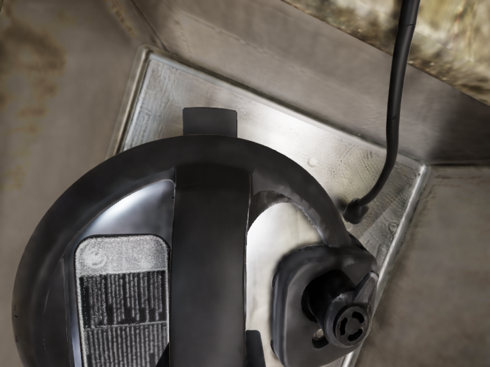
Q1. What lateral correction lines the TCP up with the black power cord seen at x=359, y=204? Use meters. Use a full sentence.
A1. Relative to the jaws, the side-to-side position of the black power cord seen at x=359, y=204 is 0.142 meters to the right.

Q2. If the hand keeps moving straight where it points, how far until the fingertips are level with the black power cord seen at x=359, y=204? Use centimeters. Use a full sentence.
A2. Only counting the approach direction, the black power cord seen at x=359, y=204 is forward of the fingertip plane by 12.3 centimeters.

